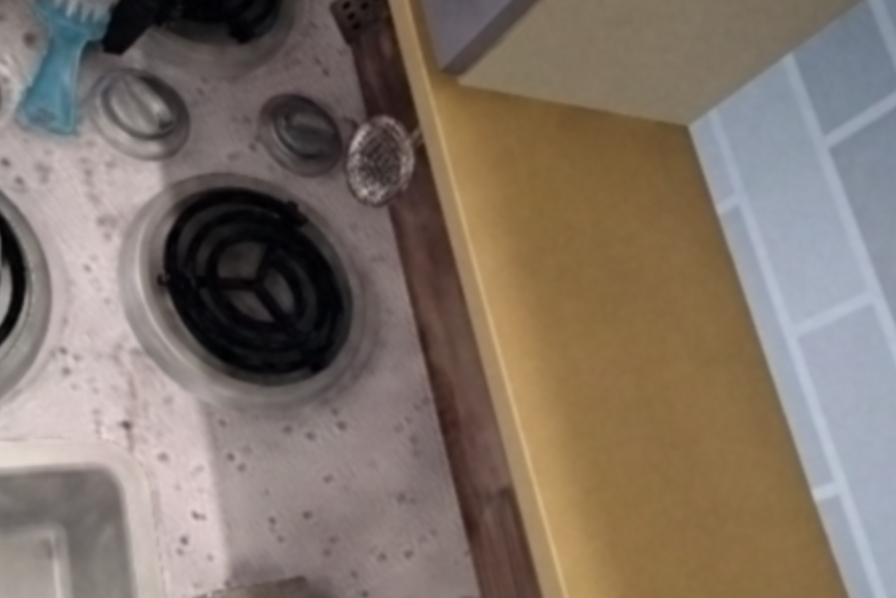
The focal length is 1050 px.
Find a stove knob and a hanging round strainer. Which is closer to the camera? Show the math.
Stove knob: pixel (288, 123), depth ~ 59.0 cm
Hanging round strainer: pixel (393, 137), depth ~ 53.3 cm
Depths: 53.3 < 59.0
Answer: hanging round strainer
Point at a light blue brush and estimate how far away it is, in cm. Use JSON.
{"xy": [59, 1], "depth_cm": 52.4}
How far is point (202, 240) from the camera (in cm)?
52.7
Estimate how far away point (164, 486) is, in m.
0.486
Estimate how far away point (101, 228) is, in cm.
51.6
